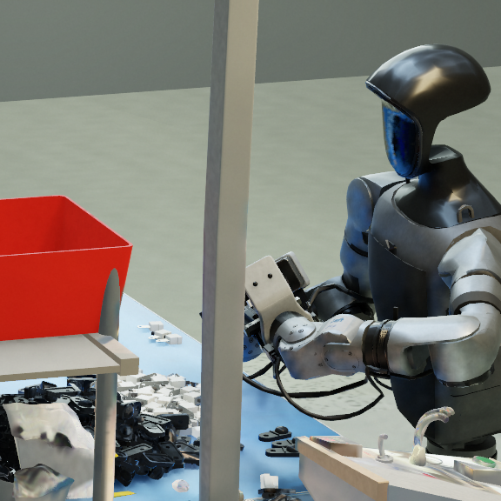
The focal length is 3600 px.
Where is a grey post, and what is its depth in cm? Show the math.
Pixel: (227, 261)
Edge pixels: (203, 249), (246, 251)
Span in the image = √((246 − 203)² + (251 − 249)²) = 43 px
Real span ≈ 4.9 cm
Depth = focal length × real span / span in the image = 3600 × 4.9 / 43 = 410.2 cm
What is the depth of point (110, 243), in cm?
407.7
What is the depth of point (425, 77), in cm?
418.6
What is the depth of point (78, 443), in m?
4.124
